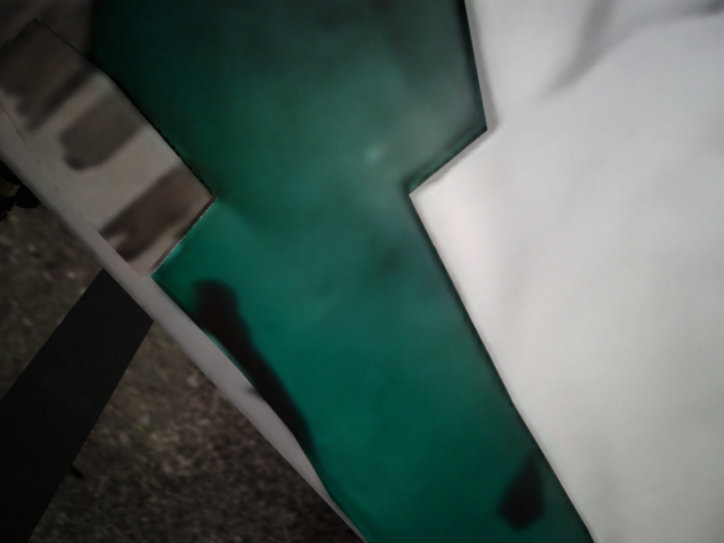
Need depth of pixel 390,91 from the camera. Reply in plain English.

Close to 0.173m.

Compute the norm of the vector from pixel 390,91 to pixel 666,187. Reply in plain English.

roughly 0.061m

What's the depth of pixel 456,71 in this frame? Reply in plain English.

Roughly 0.170m from the viewpoint.

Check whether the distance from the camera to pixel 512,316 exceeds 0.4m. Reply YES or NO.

NO

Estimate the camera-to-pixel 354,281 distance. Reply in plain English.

It's about 0.192m away.

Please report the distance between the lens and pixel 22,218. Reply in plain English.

Maybe 1.157m.

